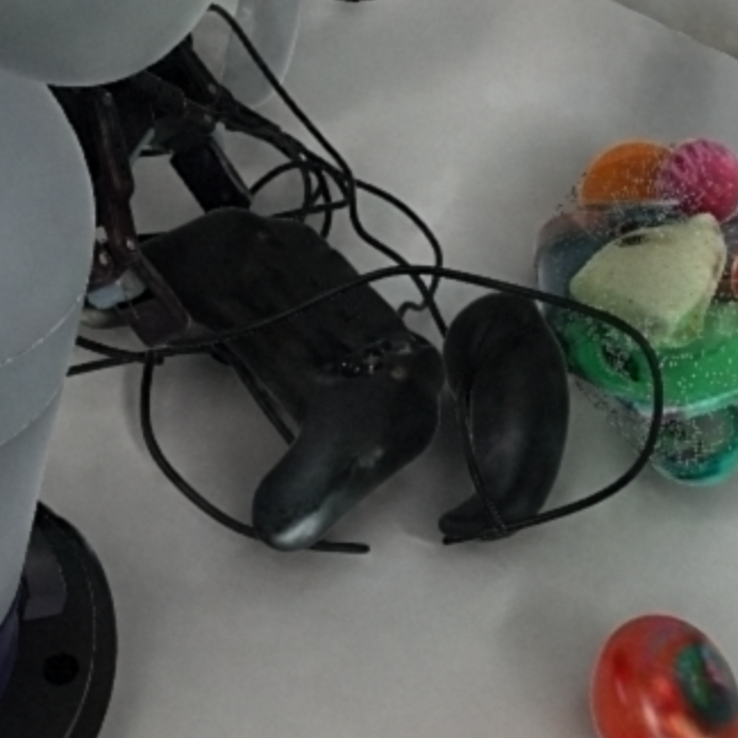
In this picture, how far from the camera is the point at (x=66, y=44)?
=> 0.217 meters
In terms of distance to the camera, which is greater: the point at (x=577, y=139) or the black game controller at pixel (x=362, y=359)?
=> the point at (x=577, y=139)
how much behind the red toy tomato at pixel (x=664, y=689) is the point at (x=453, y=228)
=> 0.214 meters
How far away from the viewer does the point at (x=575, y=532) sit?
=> 0.569 meters
